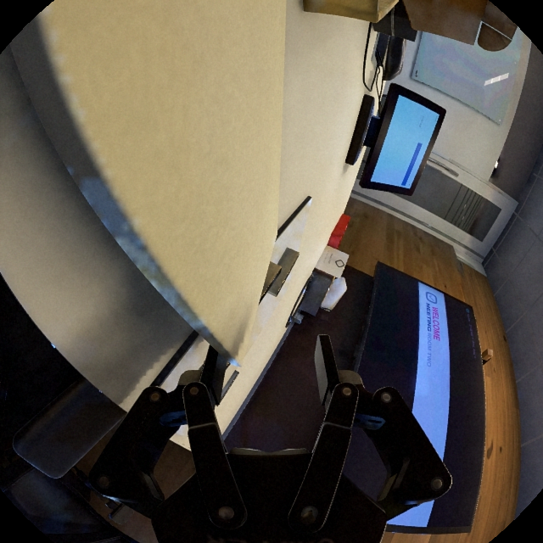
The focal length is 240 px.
Query: Verify: pixel column 297, row 336 has smaller depth from the camera than the tablet located at column 400, row 130.
Result: no
Query: how far between pixel column 297, row 336 and the tablet located at column 400, row 130
Measure in centimeters. Number only.
Result: 81.2
Query: Tell me how far into the scene pixel column 243, row 282 sits, measured from the camera. Measure in centimeters. Number only.
Result: 11.1
Query: How far off is pixel column 109, row 471 from whoever took this picture (centimeters)? Number only.
Result: 5.3
Query: Compute the depth of pixel column 270, row 124 in camera coordinates. Measure in centimeters. Number only.
Result: 9.3
Query: Which is farther out, pixel column 122, row 261 or pixel column 332, row 379?
Result: pixel column 332, row 379
Query: So how far away from us is pixel column 151, row 463 in this picture (centimeters)? Number only.
Result: 7.5
